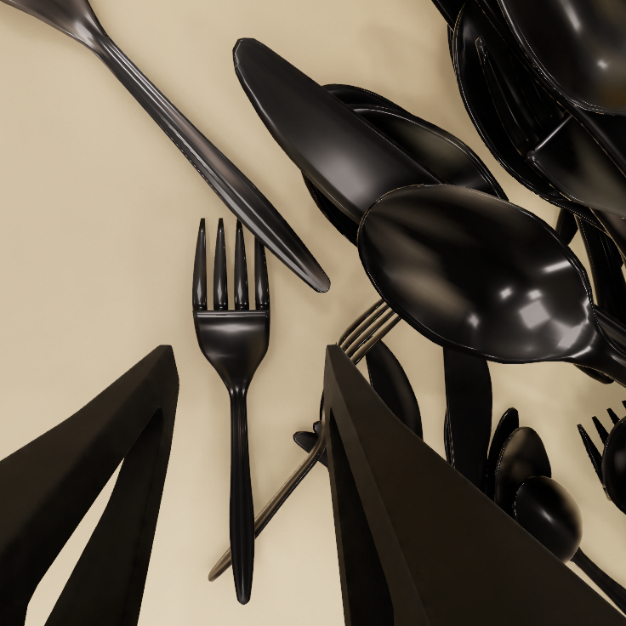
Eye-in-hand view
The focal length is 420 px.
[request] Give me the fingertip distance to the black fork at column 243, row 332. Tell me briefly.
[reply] Around 1.0 inches to the black fork at column 243, row 332.
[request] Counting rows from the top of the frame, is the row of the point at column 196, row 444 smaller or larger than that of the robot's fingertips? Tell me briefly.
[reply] The row number is larger for the point at column 196, row 444.
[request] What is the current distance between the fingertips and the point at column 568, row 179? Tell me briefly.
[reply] Around 3.3 inches to the point at column 568, row 179.
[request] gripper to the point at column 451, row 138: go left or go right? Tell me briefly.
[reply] My answer: right.
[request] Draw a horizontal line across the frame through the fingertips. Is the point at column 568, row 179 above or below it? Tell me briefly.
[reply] The point at column 568, row 179 appears above the fingertips in the frame.
